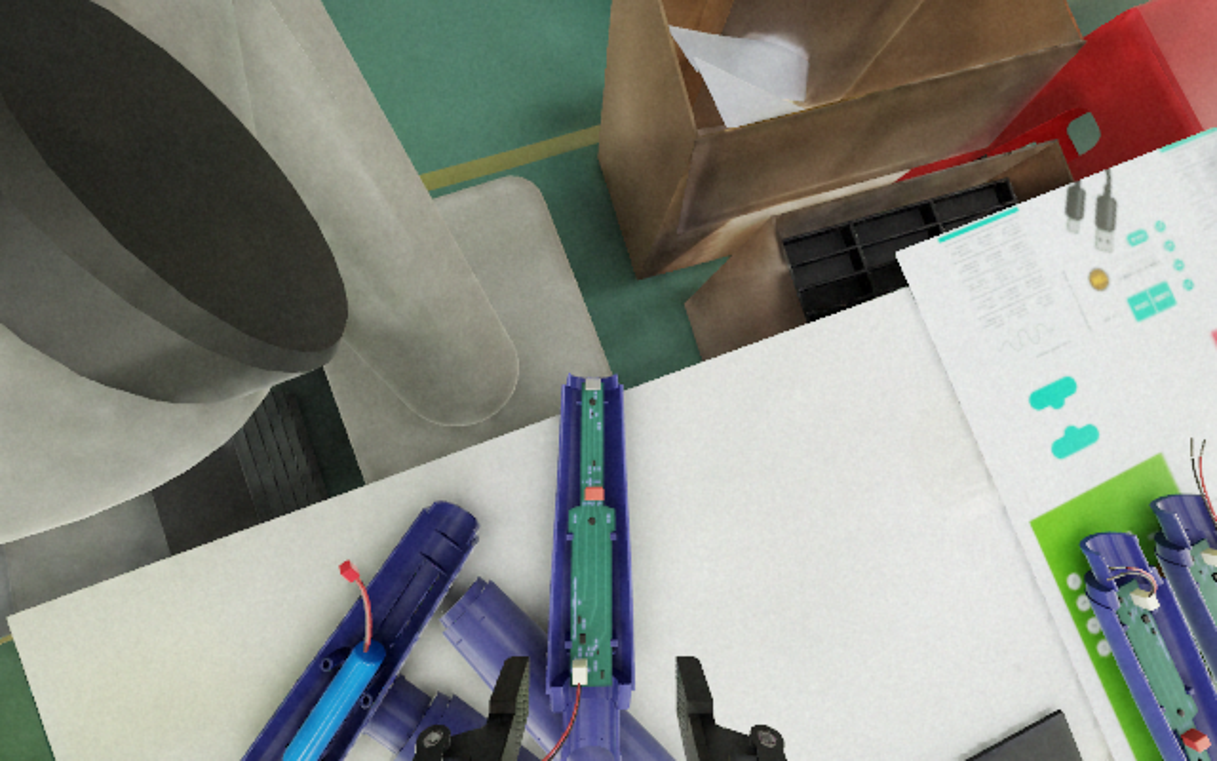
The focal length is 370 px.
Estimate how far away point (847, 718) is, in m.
0.198
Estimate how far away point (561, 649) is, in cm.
17.2
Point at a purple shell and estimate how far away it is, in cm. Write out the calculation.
Pixel: (596, 556)
Edge pixels: (587, 745), (603, 376)
Size in pixels = sqrt((603 - 587)^2 + (745 - 376)^2) = 369 px
Real size: about 16.8 cm
Depth = focal length * real size / size in pixels = 370 * 16.8 / 369 = 16.8 cm
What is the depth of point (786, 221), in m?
0.579
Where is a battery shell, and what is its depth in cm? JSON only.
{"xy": [345, 712], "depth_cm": 16.3}
